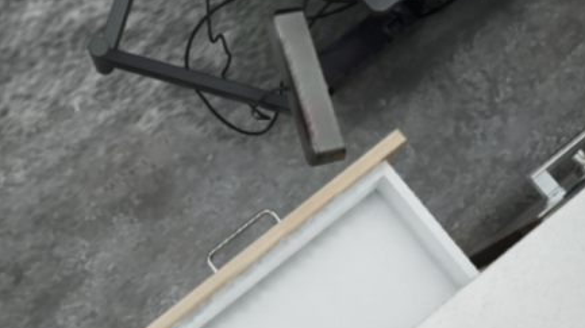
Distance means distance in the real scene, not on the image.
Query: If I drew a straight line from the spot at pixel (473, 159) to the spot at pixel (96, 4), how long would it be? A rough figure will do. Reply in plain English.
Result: Straight-line distance, the spot at pixel (473, 159) to the spot at pixel (96, 4): 0.8m.
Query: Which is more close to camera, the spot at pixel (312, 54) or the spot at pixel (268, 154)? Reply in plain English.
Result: Between the spot at pixel (312, 54) and the spot at pixel (268, 154), the one closer to the camera is the spot at pixel (312, 54).
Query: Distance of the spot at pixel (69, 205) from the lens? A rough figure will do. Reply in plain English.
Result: The distance between the lens and the spot at pixel (69, 205) is 2.2m.
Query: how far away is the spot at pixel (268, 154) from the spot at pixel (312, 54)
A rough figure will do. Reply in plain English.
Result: Measured in 3D, the distance from the spot at pixel (312, 54) to the spot at pixel (268, 154) is 1.1m.
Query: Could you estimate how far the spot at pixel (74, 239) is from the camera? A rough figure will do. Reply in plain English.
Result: The scene depth at the spot at pixel (74, 239) is 2.2m.
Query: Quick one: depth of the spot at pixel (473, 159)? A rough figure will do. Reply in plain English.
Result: From the viewpoint of this photo, the spot at pixel (473, 159) is 2.3m away.
